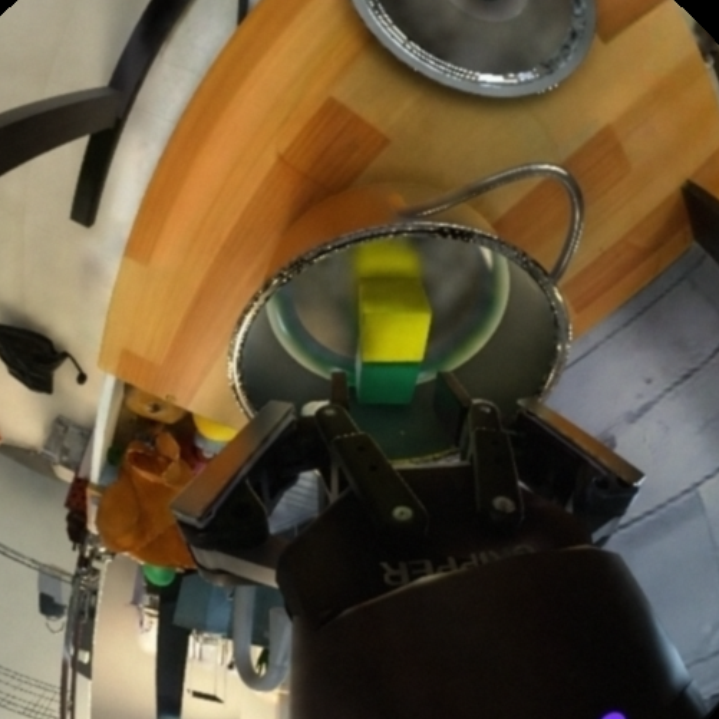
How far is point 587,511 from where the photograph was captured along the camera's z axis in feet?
0.264

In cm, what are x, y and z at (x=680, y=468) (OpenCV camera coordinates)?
(16.3, 5.2, 11.3)

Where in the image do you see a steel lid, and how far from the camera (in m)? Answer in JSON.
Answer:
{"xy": [491, 43], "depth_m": 0.084}

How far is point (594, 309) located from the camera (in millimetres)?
181

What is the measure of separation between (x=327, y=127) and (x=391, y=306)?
79 millimetres

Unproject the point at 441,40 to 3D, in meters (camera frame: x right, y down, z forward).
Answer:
(0.031, -0.117, 0.086)

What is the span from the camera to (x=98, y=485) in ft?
1.252

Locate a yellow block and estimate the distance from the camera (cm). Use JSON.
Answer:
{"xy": [405, 312], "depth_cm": 14.2}

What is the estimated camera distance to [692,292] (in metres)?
0.136

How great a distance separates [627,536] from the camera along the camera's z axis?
0.399ft

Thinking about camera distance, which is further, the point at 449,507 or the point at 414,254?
the point at 414,254

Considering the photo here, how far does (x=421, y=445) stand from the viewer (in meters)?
0.175

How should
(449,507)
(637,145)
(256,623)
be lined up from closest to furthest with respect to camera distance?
(449,507), (637,145), (256,623)

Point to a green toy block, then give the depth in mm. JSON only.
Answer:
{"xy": [381, 378], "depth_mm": 169}

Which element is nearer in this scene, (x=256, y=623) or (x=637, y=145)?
(x=637, y=145)

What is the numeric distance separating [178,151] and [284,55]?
5.8 centimetres

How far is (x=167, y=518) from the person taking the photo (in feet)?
1.226

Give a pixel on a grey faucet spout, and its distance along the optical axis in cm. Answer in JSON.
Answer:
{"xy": [282, 624], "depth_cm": 22.7}

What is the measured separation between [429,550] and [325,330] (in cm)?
13.5

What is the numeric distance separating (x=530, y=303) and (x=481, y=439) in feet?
0.221

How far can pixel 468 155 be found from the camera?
4.81 inches
